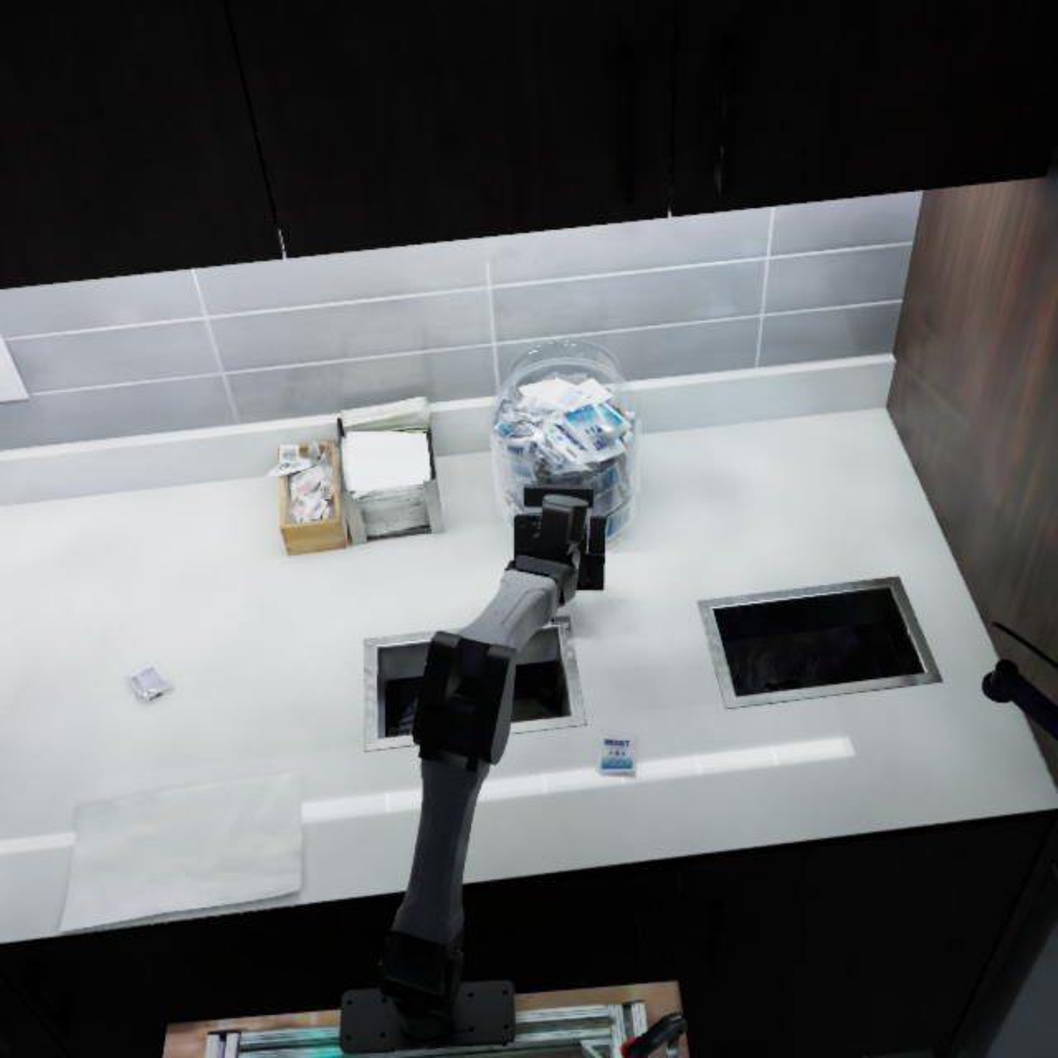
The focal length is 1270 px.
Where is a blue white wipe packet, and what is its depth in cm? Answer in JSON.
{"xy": [609, 757], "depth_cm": 161.0}
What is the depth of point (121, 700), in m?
1.723
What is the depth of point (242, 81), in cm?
121.4
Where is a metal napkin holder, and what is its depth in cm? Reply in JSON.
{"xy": [405, 450], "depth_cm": 187.6}
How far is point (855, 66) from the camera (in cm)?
126.8
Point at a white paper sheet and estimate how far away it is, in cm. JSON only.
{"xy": [171, 858], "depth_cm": 154.9}
